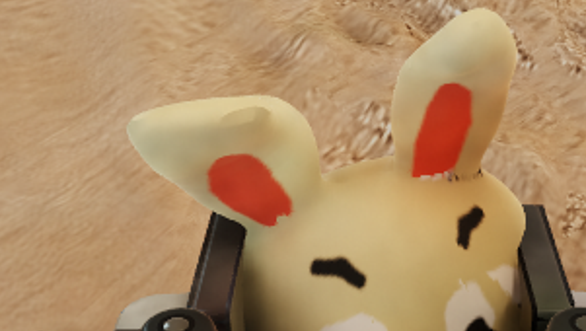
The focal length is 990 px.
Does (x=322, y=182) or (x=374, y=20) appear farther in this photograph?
(x=374, y=20)

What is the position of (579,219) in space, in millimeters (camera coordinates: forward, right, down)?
(271, 80, 15)

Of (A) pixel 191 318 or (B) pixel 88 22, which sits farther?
(B) pixel 88 22

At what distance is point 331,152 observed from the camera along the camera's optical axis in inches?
11.72

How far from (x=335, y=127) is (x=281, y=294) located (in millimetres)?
138

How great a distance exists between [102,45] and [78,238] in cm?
7.7

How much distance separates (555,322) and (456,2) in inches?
7.55

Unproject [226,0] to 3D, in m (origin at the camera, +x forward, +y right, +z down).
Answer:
(0.336, -0.022, -0.056)

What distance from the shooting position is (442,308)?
0.164 meters

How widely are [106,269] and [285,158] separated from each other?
0.397 feet

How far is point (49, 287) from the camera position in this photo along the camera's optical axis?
268 millimetres

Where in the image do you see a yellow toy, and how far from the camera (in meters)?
[405, 314], 0.163 meters

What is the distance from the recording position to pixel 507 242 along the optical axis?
0.172 m

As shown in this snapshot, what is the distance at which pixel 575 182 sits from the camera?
0.910 ft

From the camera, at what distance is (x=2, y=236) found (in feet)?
0.922

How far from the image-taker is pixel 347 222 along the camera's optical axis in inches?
6.52

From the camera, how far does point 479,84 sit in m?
0.154
